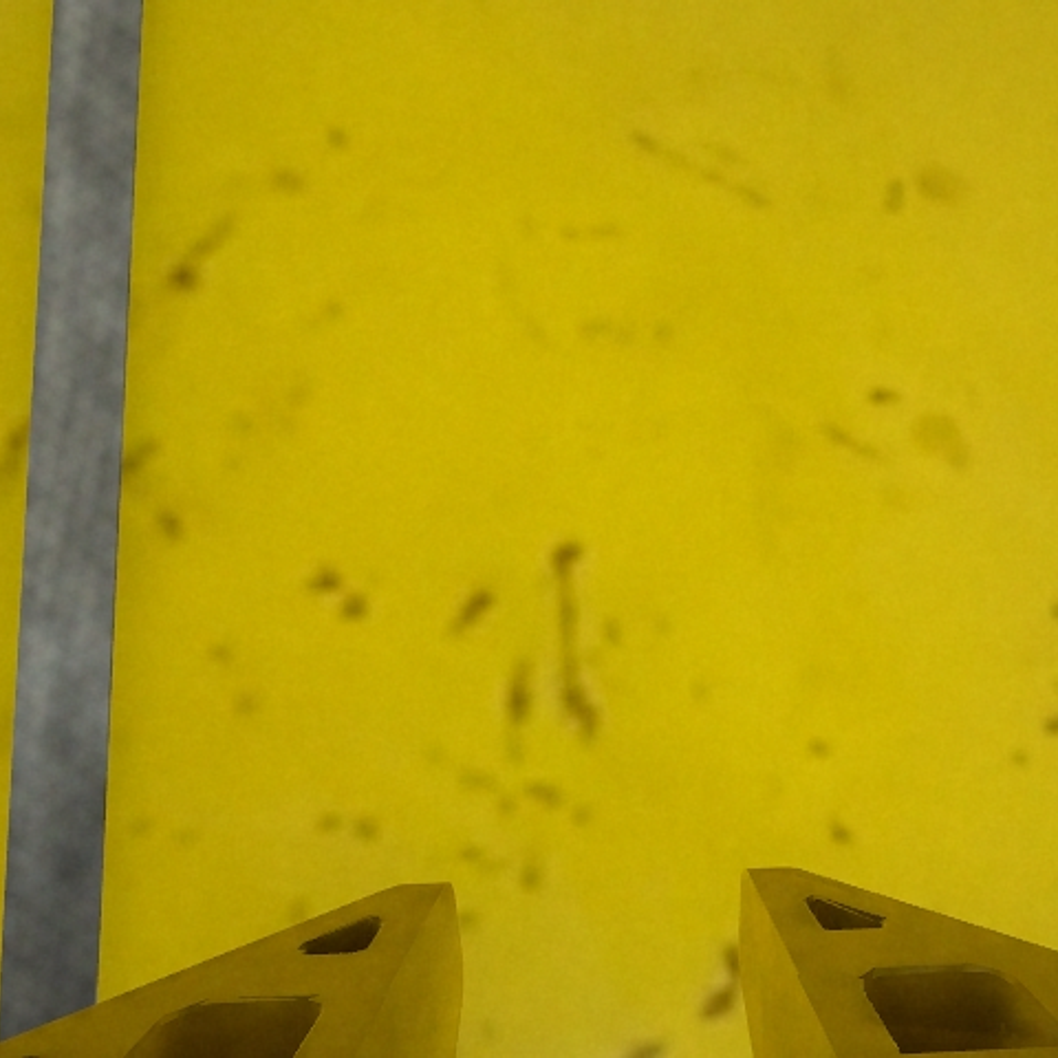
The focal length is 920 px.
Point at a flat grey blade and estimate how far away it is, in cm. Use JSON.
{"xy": [80, 677], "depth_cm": 13.1}
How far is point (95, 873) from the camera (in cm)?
12.9
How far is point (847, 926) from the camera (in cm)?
7.7
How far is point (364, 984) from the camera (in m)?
0.067
